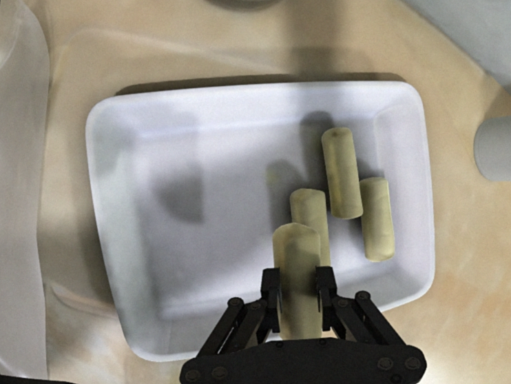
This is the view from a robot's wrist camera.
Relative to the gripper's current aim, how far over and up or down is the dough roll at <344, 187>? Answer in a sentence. Adjust 3.5 cm to the right and 1.6 cm up.
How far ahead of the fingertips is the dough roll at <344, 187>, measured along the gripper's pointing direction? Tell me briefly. Around 7.2 cm forward.
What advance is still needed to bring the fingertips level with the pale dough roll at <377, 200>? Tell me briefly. 8.0 cm ahead.
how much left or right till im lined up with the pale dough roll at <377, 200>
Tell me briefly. Looks like 6.3 cm to the right.
